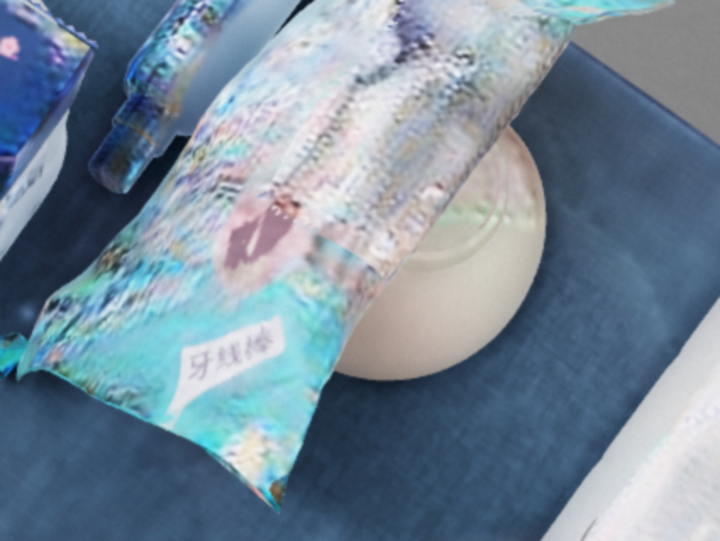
Relative to the camera, the white long box located at (715, 406) sits at a depth of 76 centimeters.
The real-world distance between point (378, 145) and point (363, 295) is approximately 5 centimeters.
The distance between the lens and point (449, 324) is 79 centimeters.
The photo places point (197, 290) at a depth of 71 centimeters.
The Euclidean distance from point (426, 95) to the white long box located at (715, 406) measures 15 centimeters.
The z-distance from the camera to point (675, 429) is 76 centimeters.
Point (363, 295) has a depth from the camera of 70 centimeters.
Point (426, 95) sits 72 centimeters from the camera.
